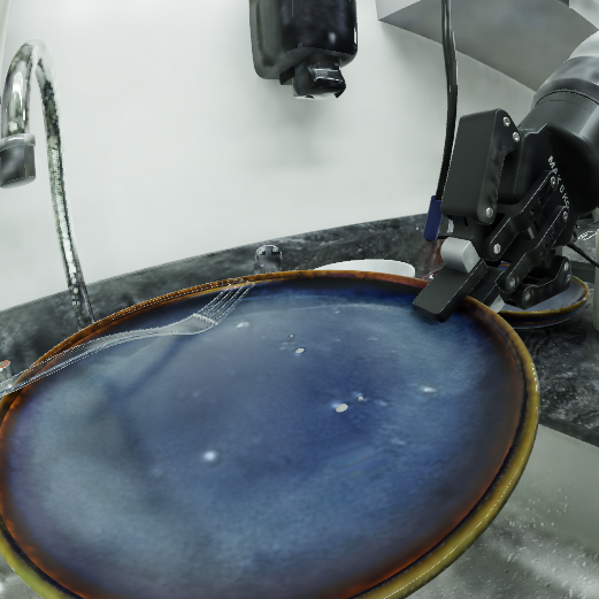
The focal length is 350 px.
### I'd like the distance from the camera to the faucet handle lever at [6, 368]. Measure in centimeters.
It's 24.0 centimeters away.

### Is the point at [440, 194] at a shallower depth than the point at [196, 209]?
yes

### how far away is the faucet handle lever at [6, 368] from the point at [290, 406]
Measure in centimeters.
Around 30.0 centimeters, point to point.

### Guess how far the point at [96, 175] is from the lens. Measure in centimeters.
About 31.9 centimeters.

